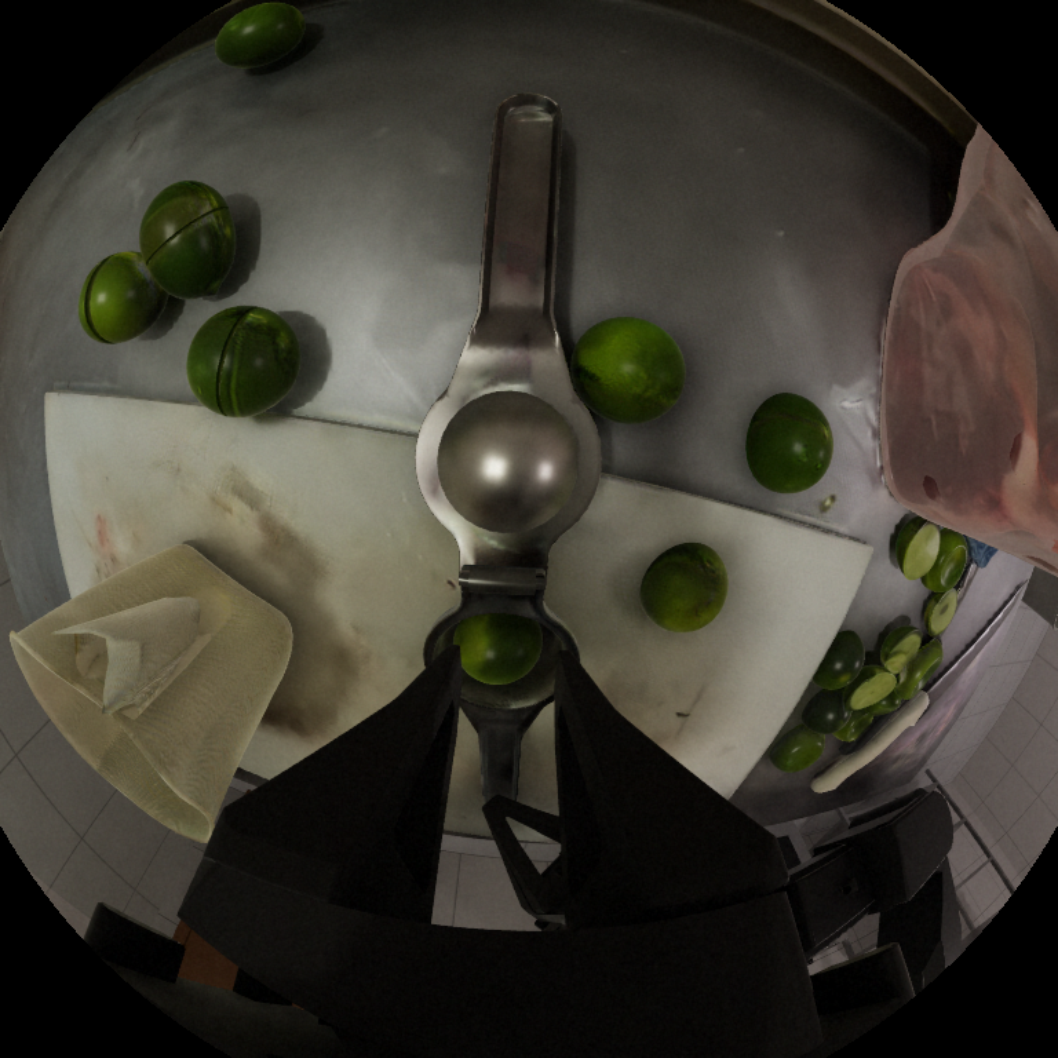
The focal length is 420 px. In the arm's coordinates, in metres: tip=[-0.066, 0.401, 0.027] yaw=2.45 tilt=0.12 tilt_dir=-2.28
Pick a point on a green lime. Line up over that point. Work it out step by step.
Green lime: at (616, 360)
Where the gripper would land: (512, 591)
Error right in the image ≈ 0.034 m
Error up in the image ≈ 0.084 m
Image right, in the arm's axes = (cos(yaw), sin(yaw)) = (cos(2.45), sin(2.45)) = (-0.770, 0.638)
Image up, in the arm's axes = (-sin(yaw), cos(yaw)) = (-0.638, -0.770)
Move = error right · image right + error up · image up = 0.034 · (-0.770, 0.638) + 0.084 · (-0.638, -0.770) = (-0.080, -0.043) m
Target = tip + move = (-0.066, 0.401) + (-0.080, -0.043) = (-0.146, 0.358) m
Distance to move = √((-0.080)² + (-0.043)²) = 0.091 m
Lined up to begin with (within 0.02 m)? 0.091 ≥ 0.02, so no
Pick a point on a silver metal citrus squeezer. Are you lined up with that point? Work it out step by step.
Silver metal citrus squeezer: at (542, 452)
Where the gripper would land: (512, 591)
Error right in the image ≈ 0.007 m
Error up in the image ≈ 0.051 m
Image right, in the arm's axes = (cos(yaw), sin(yaw)) = (cos(2.45), sin(2.45)) = (-0.770, 0.638)
Image up, in the arm's axes = (-sin(yaw), cos(yaw)) = (-0.638, -0.770)
Move = error right · image right + error up · image up = 0.007 · (-0.770, 0.638) + 0.051 · (-0.638, -0.770) = (-0.038, -0.035) m
Target = tip + move = (-0.066, 0.401) + (-0.038, -0.035) = (-0.104, 0.366) m
Distance to move = √((-0.038)² + (-0.035)²) = 0.052 m
Lined up (within 0.02 m)? 0.052 ≥ 0.02, so no
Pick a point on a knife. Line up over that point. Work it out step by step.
Knife: at (842, 772)
Where the gripper would land: (512, 591)
Error right in the image ≈ 0.295 m
Error up in the image ≈ -0.201 m
Image right, in the arm's axes = (cos(yaw), sin(yaw)) = (cos(2.45), sin(2.45)) = (-0.770, 0.638)
Image up, in the arm's axes = (-sin(yaw), cos(yaw)) = (-0.638, -0.770)
Move = error right · image right + error up · image up = 0.295 · (-0.770, 0.638) + (-0.201) · (-0.638, -0.770) = (-0.099, 0.343) m
Target = tip + move = (-0.066, 0.401) + (-0.099, 0.343) = (-0.165, 0.744) m
Distance to move = √((-0.099)² + 0.343²) = 0.357 m
Lined up to begin with (within 0.02 m)? 0.357 ≥ 0.02, so no
